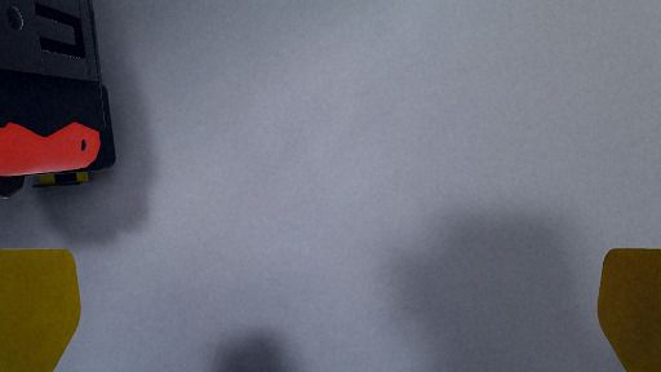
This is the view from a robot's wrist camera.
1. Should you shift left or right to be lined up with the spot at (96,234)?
left
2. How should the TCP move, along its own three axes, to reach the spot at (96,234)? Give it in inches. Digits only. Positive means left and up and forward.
3.5, -1.1, 3.8
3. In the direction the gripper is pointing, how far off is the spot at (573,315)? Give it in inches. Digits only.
3.6
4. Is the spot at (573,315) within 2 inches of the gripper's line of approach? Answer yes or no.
No
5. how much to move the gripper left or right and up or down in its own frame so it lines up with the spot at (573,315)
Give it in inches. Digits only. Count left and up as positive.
-3.6, -2.3
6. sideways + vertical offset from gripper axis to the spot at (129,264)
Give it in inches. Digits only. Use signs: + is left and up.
3.0, -1.5
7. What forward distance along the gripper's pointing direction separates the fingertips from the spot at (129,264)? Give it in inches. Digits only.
3.8
